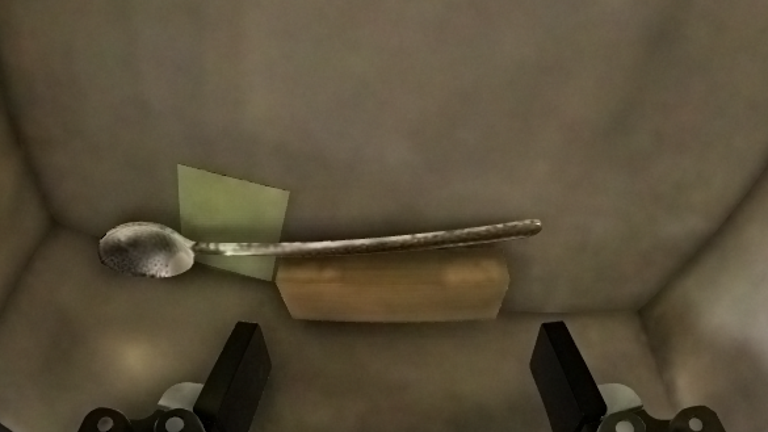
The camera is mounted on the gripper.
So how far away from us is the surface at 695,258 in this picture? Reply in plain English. The surface at 695,258 sits 5.3 inches from the camera.
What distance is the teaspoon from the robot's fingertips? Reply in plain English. The teaspoon sits 4.2 inches from the gripper's fingertips.
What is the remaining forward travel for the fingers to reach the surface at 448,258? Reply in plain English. In the pointing direction, the distance still to close between the jaws and the surface at 448,258 is 0.4 inches.
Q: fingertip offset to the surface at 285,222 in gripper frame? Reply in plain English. To land the fingertips on the surface at 285,222, translate the gripper 1.5 inches left, 1.3 inches up and 0.4 inches forward.
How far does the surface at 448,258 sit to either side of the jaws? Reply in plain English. Seen from the wrist camera, the surface at 448,258 is offset from the fingertips by 0.6 inches right.
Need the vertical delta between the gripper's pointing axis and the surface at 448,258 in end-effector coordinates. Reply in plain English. The up/down offset of the surface at 448,258 from the tool axis, in the tool frame, is 0.8 inches up.
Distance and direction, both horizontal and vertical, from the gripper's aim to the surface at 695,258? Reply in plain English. To point right at the surface at 695,258, I need to shift 5.4 inches right and 0.2 inches up.
